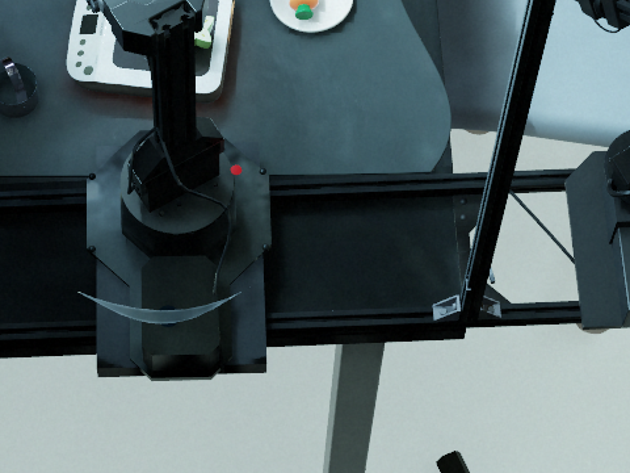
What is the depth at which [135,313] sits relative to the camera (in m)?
2.195

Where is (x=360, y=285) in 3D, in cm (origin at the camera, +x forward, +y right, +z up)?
(250.1, 5.1, -5.5)

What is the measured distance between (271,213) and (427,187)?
179 millimetres

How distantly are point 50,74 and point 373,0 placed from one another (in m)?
0.393

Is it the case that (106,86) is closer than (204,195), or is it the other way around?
(204,195)

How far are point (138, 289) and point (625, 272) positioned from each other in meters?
0.530

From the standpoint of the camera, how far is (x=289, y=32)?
8.646 feet

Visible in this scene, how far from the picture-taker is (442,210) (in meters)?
2.543

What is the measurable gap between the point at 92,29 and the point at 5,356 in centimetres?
40.1

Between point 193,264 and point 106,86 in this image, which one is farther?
point 106,86

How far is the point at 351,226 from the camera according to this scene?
8.305ft

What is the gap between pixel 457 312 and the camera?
8.013 ft

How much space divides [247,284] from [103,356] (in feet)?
0.583

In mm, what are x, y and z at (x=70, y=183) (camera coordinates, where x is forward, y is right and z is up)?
(2544, -279, 61)

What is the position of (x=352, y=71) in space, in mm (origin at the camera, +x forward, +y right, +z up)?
(2615, 44, 193)

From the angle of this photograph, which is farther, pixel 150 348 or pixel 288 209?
pixel 288 209

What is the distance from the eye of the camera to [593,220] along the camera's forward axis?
2513 mm

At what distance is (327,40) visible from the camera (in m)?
2.632

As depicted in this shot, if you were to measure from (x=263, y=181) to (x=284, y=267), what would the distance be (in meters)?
0.098

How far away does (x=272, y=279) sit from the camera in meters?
2.501

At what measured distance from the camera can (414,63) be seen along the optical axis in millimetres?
2622
